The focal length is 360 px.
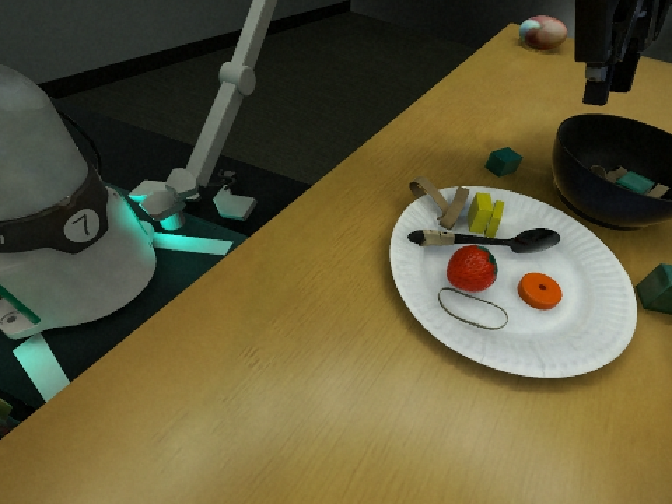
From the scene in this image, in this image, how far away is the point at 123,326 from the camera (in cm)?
43.6

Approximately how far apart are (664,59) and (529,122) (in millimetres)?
796

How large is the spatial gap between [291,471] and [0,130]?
0.32 m

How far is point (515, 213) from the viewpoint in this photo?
0.38 m

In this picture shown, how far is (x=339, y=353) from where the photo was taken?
279 mm

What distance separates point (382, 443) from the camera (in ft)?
0.77

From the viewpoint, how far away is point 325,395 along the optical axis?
0.26 m

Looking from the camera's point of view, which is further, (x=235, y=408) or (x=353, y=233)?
(x=353, y=233)

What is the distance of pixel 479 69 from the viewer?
2.250ft

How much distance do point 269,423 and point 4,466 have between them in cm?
15.0

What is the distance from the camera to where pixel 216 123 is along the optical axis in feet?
1.54

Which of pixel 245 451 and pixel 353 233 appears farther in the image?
pixel 353 233

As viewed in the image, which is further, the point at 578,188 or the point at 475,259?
the point at 578,188

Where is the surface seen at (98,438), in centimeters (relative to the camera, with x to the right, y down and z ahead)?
(-14.6, 11.7, 24.2)

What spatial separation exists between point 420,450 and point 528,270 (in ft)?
0.66

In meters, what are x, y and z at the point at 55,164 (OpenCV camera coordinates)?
(-0.237, -0.075, 0.335)

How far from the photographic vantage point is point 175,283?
479mm

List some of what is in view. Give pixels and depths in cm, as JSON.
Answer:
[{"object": "green block", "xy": [662, 290], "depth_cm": 28.7}, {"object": "black spoon", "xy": [525, 245], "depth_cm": 33.1}, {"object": "wide brown band", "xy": [451, 219], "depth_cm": 36.2}, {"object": "toy strawberry", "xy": [462, 273], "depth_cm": 29.2}, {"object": "orange disc", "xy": [545, 286], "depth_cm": 30.6}]
